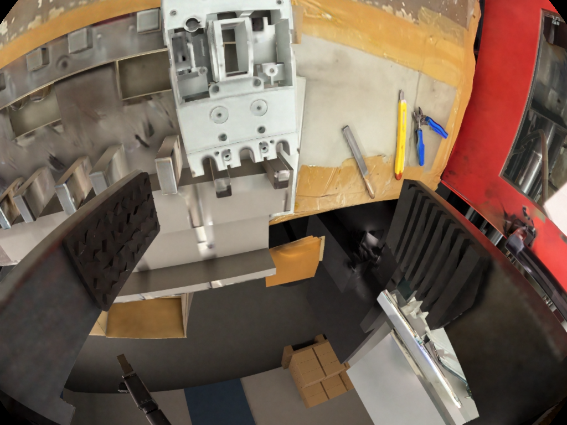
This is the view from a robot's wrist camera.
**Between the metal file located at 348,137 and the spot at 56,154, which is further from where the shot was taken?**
metal file located at 348,137

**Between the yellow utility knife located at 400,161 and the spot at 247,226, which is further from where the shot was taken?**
yellow utility knife located at 400,161

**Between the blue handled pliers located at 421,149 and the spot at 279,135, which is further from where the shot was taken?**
blue handled pliers located at 421,149

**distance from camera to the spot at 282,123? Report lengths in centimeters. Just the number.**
14.5

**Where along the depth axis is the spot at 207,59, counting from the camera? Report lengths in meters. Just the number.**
0.127

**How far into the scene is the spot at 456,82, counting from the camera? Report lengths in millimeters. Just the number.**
279

